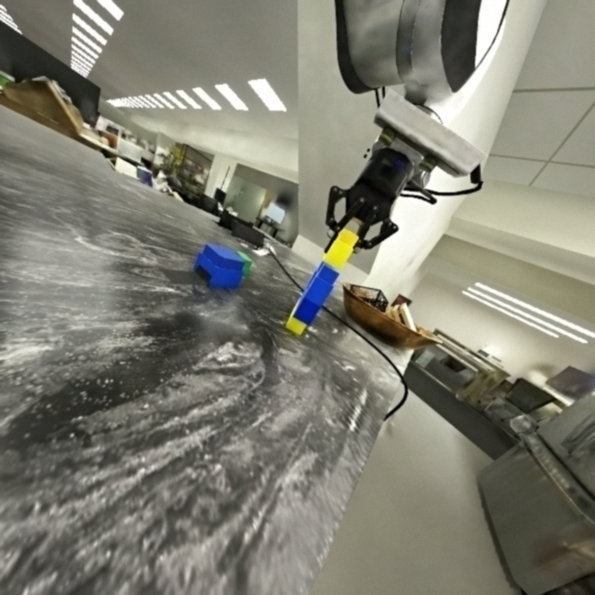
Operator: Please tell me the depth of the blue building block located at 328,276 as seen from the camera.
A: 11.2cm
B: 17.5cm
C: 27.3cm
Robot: C
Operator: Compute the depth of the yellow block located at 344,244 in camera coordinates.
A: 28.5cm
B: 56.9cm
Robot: A
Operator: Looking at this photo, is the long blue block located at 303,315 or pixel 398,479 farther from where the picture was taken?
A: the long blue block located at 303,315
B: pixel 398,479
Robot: B
